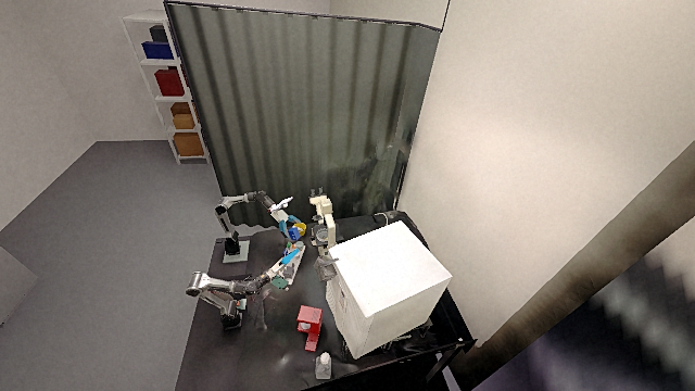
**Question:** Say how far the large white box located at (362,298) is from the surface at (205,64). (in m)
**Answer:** Roughly 2.01 metres in a straight line.

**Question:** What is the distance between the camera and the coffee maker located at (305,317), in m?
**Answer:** The coffee maker located at (305,317) sits about 1.45 metres away.

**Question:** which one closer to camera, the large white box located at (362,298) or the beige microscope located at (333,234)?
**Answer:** The large white box.

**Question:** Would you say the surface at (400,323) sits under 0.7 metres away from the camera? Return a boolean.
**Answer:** False

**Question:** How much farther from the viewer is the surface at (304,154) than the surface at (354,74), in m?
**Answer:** Roughly 0.44 metres.

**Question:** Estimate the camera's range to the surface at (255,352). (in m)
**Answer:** About 1.43 metres.

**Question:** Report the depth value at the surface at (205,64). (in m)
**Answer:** Approximately 1.98 metres.

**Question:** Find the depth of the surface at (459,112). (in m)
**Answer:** About 1.57 metres from the camera.

